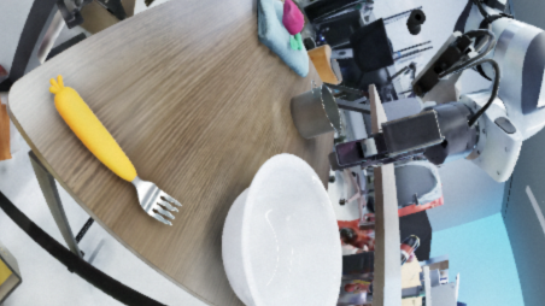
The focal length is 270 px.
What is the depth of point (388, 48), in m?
1.777
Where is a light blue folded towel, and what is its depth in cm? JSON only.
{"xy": [276, 34], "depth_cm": 49.2}
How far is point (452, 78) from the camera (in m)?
0.302
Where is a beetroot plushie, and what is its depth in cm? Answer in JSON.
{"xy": [288, 22], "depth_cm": 53.1}
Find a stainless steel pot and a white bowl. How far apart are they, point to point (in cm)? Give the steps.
Stainless steel pot: pixel (323, 113), depth: about 48.5 cm
White bowl: pixel (270, 277), depth: about 29.6 cm
Difference across the image: about 21.7 cm
Depth difference = 48.5 - 29.6 = 18.9 cm
Straight-line distance = sqrt(difference across the image^2 + depth difference^2) = sqrt(21.7^2 + 18.9^2) = 28.8 cm
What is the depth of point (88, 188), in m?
0.156
